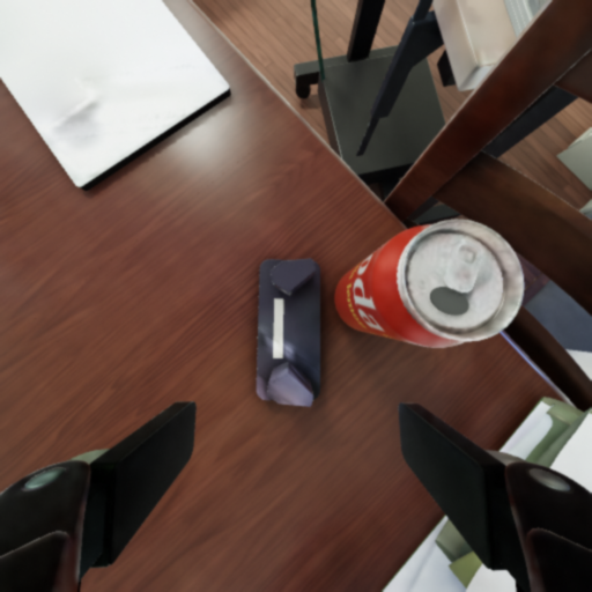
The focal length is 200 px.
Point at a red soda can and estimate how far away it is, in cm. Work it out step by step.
Pixel: (389, 295)
Edge pixels: (416, 226), (441, 347)
Size in the image = √((441 − 416)² + (347 − 226)²) = 124 px
True size ≈ 6.0 cm
Distance = focal length × true size ÷ size in the image = 200 × 6.0 ÷ 124 = 9.7 cm
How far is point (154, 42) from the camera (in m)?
0.23
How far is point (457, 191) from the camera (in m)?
0.19
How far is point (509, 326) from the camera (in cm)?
26.6
